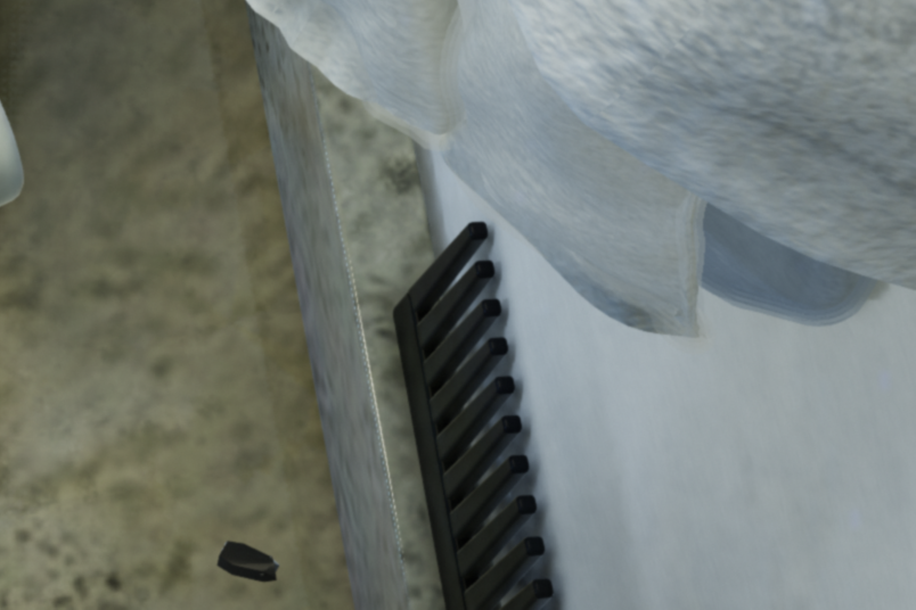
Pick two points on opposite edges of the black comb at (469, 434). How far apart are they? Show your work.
Physical size ≈ 7.4 cm
Edges: (437, 257), (499, 601)
Size in pixels = √((499 - 437)² + (601 - 257)²) = 350 px
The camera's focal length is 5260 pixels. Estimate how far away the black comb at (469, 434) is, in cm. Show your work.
Distance = focal length × physical size / size in pixels = 5260 × 7.4 / 350 = 111.2 cm
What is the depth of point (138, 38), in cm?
122.4
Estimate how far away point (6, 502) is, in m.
1.188
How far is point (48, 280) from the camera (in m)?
1.205
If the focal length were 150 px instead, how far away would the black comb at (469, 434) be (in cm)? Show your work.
Distance = focal length × physical size / size in pixels = 150 × 7.4 / 350 = 3.2 cm
